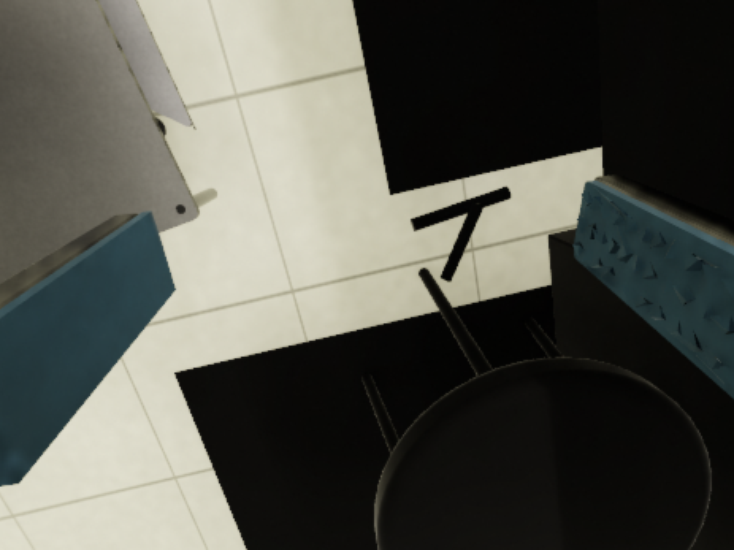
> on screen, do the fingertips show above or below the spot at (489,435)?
above
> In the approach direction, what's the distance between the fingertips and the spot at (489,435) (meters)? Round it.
0.25 m
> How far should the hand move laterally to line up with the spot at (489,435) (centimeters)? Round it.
15 cm right
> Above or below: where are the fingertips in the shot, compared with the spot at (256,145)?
below
